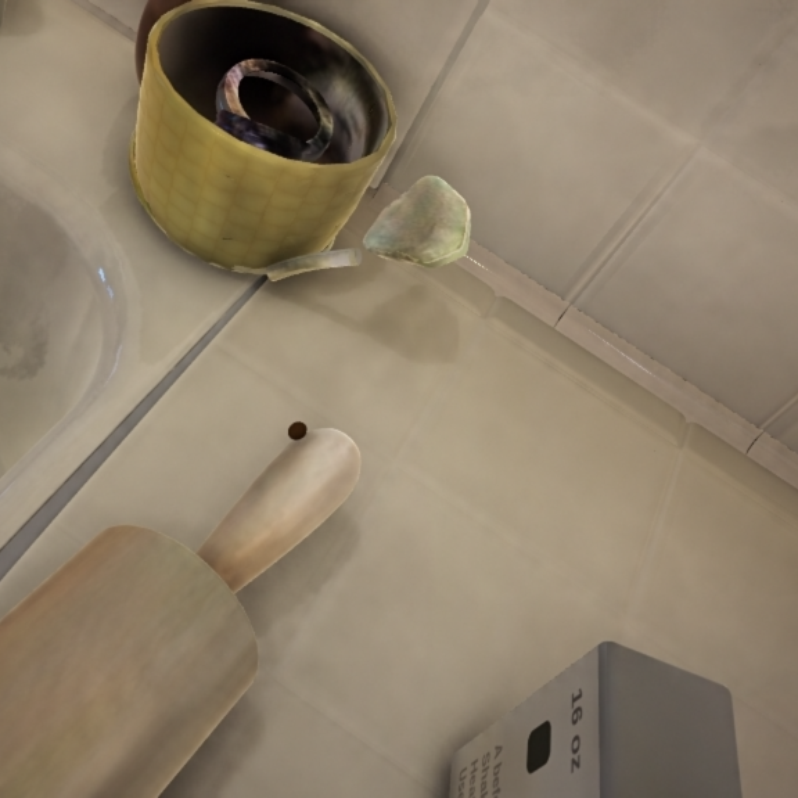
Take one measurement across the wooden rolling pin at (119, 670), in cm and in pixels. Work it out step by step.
Actual size ≈ 6.1 cm
Opposite edges: (42, 582), (193, 754)
Size in the image = √((193 − 42)² + (754 − 582)²) = 229 px
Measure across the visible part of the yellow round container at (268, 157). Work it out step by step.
Actual size ≈ 10.2 cm
Opposite edges: (137, 110), (377, 168)
Size in the image = √((377 − 137)² + (168 − 110)²) = 247 px
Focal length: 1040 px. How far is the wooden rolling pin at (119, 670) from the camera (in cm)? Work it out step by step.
Distance = focal length × actual size / size in the image = 1040 × 6.1 / 229 = 27.7 cm
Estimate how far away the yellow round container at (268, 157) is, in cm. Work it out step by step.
Distance = focal length × actual size / size in the image = 1040 × 10.2 / 247 = 42.9 cm
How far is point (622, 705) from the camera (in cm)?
26.9
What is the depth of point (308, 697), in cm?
34.4
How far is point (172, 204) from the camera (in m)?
0.431
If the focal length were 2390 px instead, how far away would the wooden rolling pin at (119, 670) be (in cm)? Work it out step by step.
Distance = focal length × actual size / size in the image = 2390 × 6.1 / 229 = 63.7 cm
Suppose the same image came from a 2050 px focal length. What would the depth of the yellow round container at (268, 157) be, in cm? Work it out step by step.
Distance = focal length × actual size / size in the image = 2050 × 10.2 / 247 = 84.7 cm
